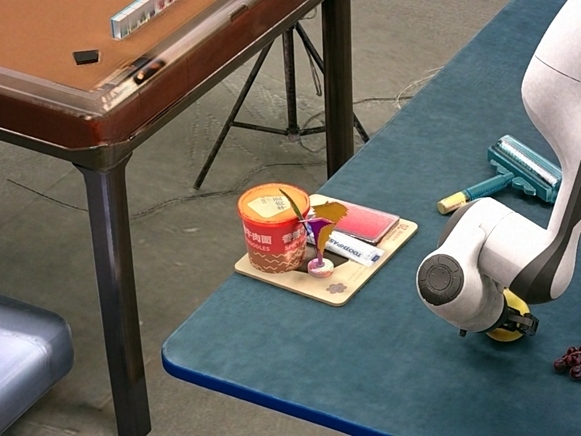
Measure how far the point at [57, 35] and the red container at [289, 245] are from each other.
1.00 metres
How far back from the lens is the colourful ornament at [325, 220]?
2.73 metres
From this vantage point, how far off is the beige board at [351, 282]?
2.82 metres
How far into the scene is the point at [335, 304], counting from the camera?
2.78 metres
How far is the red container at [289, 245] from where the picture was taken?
2.82 metres
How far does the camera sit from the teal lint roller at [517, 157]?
3.05 metres
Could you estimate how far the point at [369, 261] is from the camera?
2.87 metres
